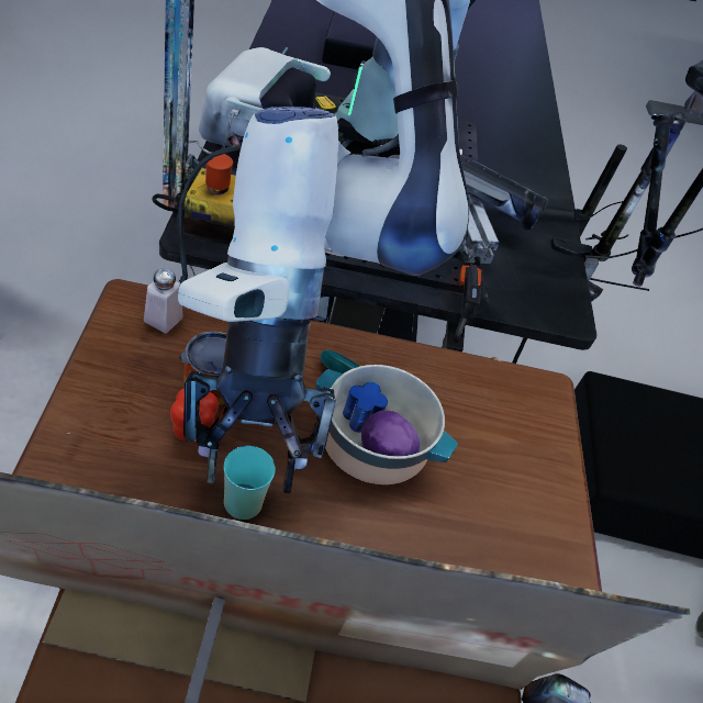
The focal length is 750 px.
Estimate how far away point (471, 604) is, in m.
0.621
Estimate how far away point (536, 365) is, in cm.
201.3
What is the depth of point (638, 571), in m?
1.626
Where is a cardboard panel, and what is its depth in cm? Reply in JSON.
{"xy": [169, 582], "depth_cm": 70.9}
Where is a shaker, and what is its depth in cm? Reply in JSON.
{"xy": [163, 302], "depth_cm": 86.4}
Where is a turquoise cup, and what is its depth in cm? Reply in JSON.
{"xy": [246, 476], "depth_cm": 75.3}
